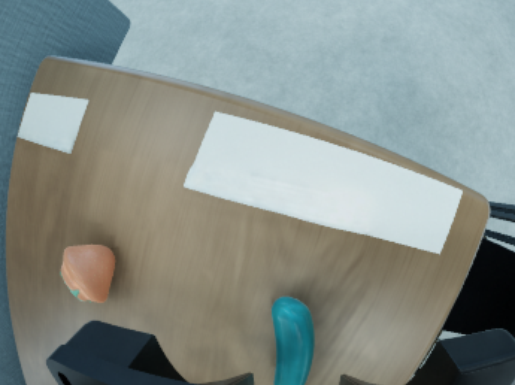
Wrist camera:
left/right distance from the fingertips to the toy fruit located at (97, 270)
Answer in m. Roughly 0.123 meters left.
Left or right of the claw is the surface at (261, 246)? Going by the photo, left.
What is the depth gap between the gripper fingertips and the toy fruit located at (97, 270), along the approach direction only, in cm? Around 1.2 centimeters forward.
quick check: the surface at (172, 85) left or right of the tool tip Left.
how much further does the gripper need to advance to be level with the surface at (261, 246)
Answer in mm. About 40 millimeters along the axis.
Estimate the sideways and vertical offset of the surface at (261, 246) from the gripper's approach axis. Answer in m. In the gripper frame, pointing the fingers straight at the surface at (261, 246) calls for a shift of 0.021 meters left and 0.069 meters up.
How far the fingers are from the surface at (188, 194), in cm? The fingertips are 12.7 centimeters from the surface at (188, 194).
